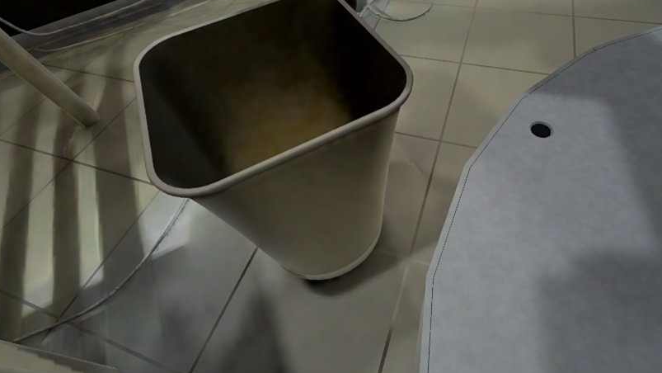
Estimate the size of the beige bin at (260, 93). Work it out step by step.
True size ≈ 24.4 cm
Opposite edges: (161, 37), (386, 179)
Apparent size = sqrt((386 - 161)^2 + (179 - 37)^2) = 266 px
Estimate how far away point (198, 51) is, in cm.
34.0
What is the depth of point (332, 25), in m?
0.362
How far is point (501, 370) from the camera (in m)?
0.130
